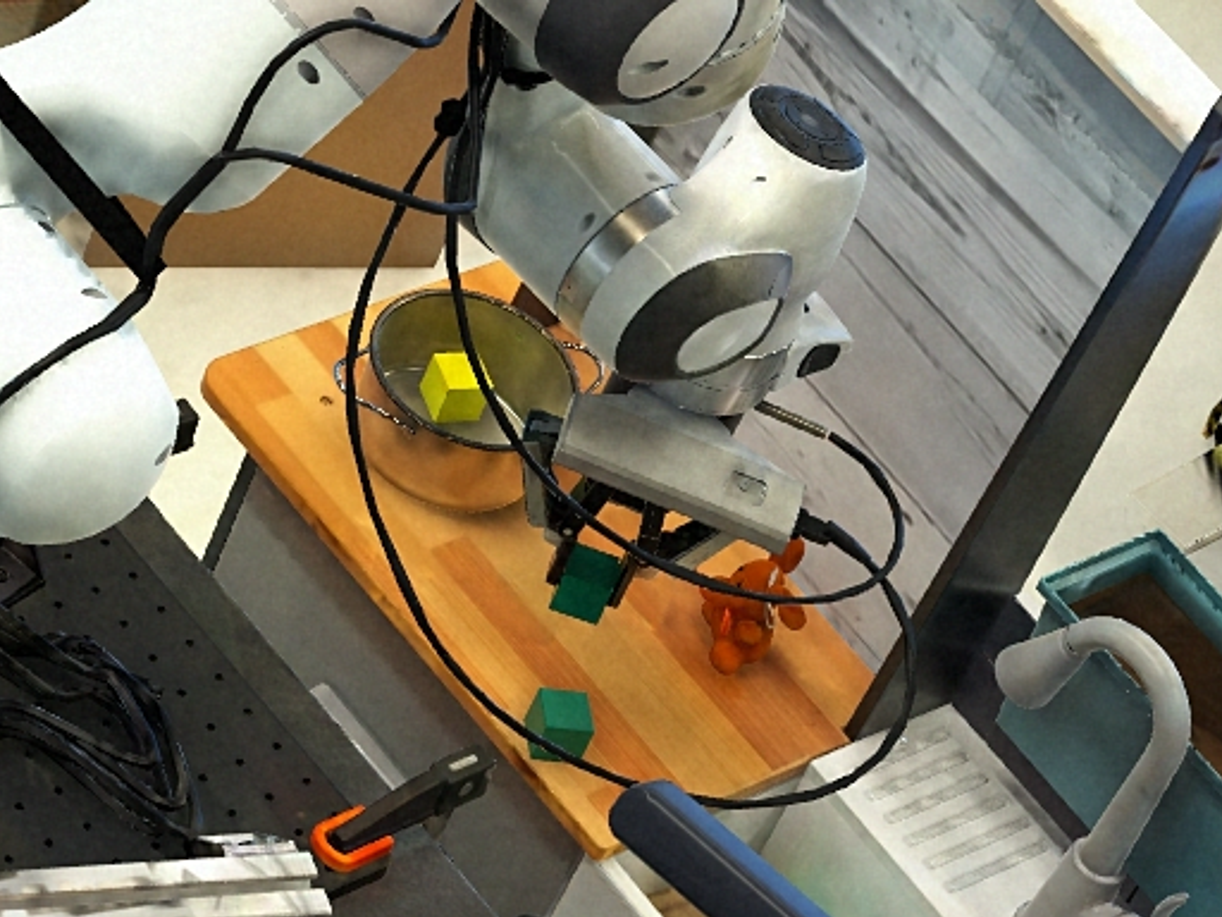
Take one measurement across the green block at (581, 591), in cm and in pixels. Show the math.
True size: about 4.1 cm
Opposite edges: (572, 618), (597, 549)
Apparent size = sqrt((597 - 572)^2 + (618 - 549)^2) = 73 px
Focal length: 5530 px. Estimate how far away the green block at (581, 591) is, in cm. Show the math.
Depth = focal length * true size / apparent size = 5530 * 4.1 / 73 = 310.6 cm
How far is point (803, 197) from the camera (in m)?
2.834
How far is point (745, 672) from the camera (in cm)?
320.6
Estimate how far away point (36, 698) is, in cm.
281.8
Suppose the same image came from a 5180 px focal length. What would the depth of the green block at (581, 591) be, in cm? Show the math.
Depth = focal length * true size / apparent size = 5180 * 4.1 / 73 = 290.9 cm
